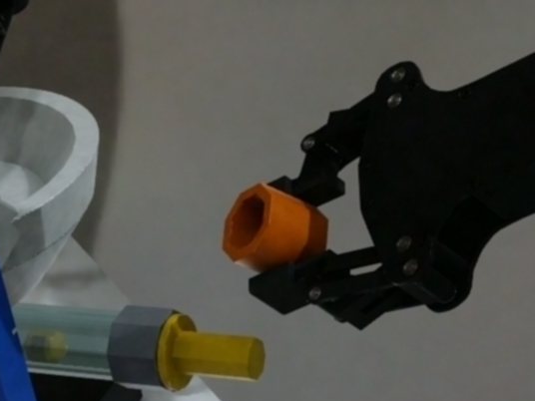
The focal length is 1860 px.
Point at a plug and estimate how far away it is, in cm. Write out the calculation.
Pixel: (180, 359)
Endpoints: (157, 352), (265, 352)
Size in pixels = 265 − 157 = 108 px
Real size ≈ 3.9 cm
Distance from the camera = focal length × real size ÷ size in pixels = 1860 × 3.9 ÷ 108 = 67.2 cm
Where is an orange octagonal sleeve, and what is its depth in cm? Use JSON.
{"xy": [266, 244], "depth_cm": 65.1}
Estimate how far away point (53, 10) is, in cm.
134.6
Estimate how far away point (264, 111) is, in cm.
144.6
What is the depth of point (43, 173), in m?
0.707
